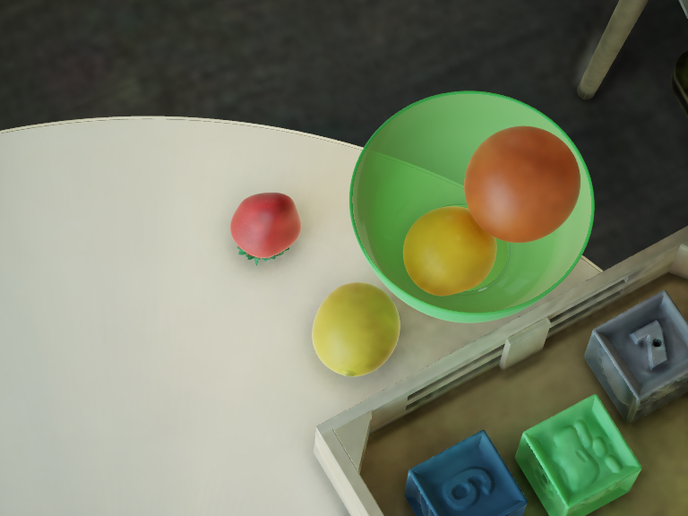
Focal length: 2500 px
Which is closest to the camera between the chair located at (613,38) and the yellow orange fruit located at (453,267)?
The yellow orange fruit
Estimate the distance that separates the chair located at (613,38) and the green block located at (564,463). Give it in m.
1.23 m
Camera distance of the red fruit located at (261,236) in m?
1.59 m
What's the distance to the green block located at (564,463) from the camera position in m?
1.52 m
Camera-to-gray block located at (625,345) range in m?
1.56 m
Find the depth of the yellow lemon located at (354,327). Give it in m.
1.56 m
